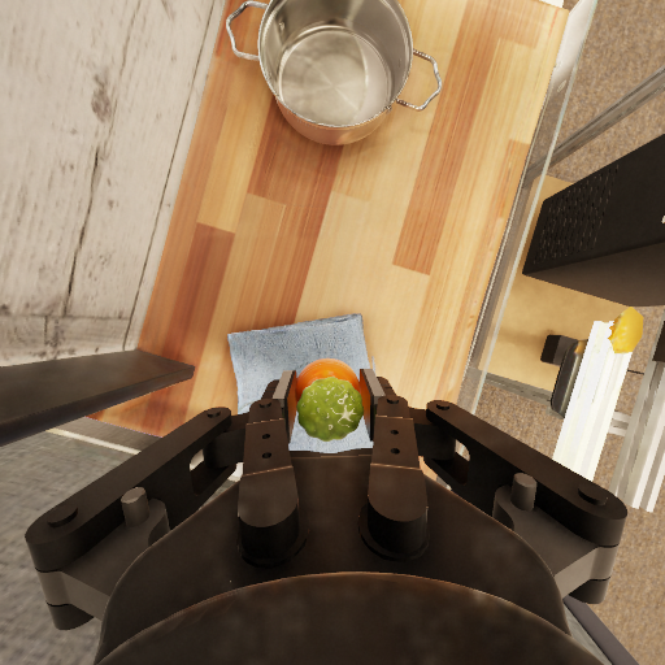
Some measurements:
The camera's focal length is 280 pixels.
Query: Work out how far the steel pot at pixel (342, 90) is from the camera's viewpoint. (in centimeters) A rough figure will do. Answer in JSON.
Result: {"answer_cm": 21}
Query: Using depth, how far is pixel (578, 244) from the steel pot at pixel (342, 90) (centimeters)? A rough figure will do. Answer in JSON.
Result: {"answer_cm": 46}
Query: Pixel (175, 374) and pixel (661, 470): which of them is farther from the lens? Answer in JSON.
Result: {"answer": "pixel (661, 470)"}
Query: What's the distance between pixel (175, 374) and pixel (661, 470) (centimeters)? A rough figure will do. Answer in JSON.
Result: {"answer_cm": 38}
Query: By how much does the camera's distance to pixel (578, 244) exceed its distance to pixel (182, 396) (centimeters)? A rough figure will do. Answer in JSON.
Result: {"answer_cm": 24}
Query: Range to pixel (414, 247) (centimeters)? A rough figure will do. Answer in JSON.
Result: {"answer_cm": 21}
